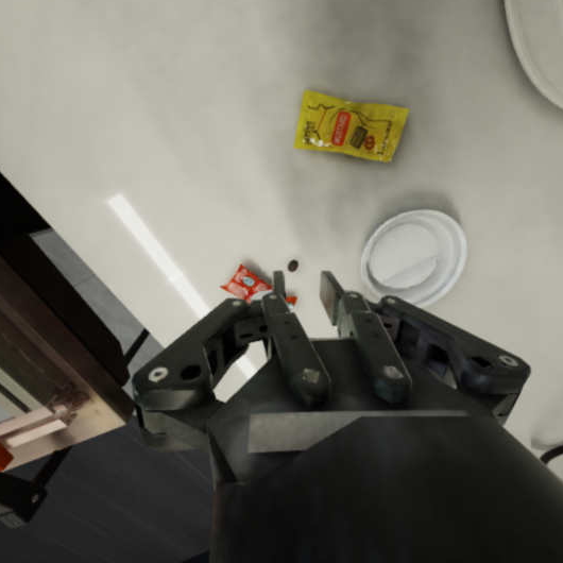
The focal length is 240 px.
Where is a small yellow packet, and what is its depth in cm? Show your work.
Location: (359, 130)
Opposite edges: (299, 118), (400, 136)
Apparent size = √((400 - 299)² + (136 - 118)²) = 103 px
Physical size ≈ 7.6 cm
Depth = focal length × physical size / apparent size = 240 × 7.6 / 103 = 17.7 cm
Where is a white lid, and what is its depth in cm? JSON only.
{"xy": [398, 258], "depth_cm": 21.9}
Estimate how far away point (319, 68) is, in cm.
16.7
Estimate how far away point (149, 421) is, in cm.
7.2
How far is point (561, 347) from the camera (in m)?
0.280
